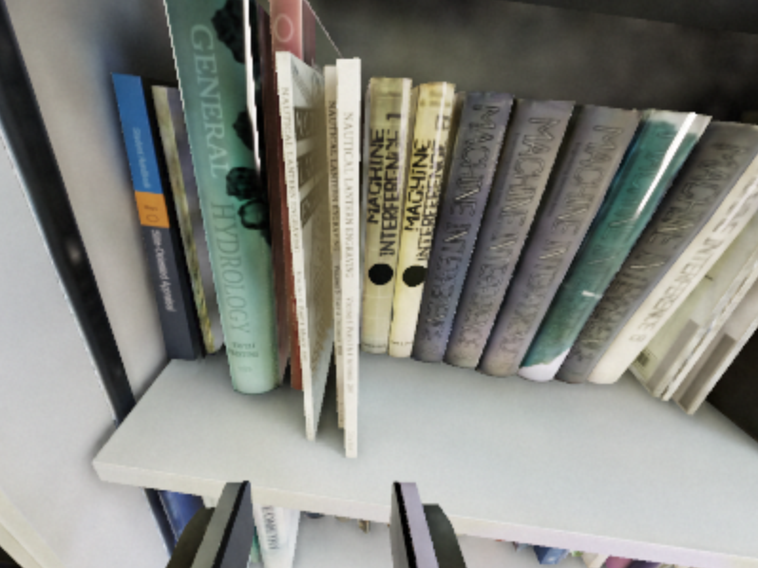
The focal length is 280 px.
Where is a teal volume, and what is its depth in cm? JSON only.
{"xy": [673, 139], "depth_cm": 19.5}
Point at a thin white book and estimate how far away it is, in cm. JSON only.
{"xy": [350, 124], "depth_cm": 11.0}
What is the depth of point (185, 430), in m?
0.214
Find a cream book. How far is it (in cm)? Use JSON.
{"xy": [390, 164], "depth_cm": 21.9}
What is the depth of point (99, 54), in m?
0.164
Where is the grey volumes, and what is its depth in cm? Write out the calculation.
Position in the image: (557, 211)
Edges: (490, 376), (609, 108)
Apparent size = √((609 - 490)² + (376 - 108)²) = 293 px
Actual size ≈ 25.1 cm
Distance from the camera = focal length · actual size / apparent size = 280 · 25.1 / 293 = 24.0 cm
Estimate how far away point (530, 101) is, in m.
0.198
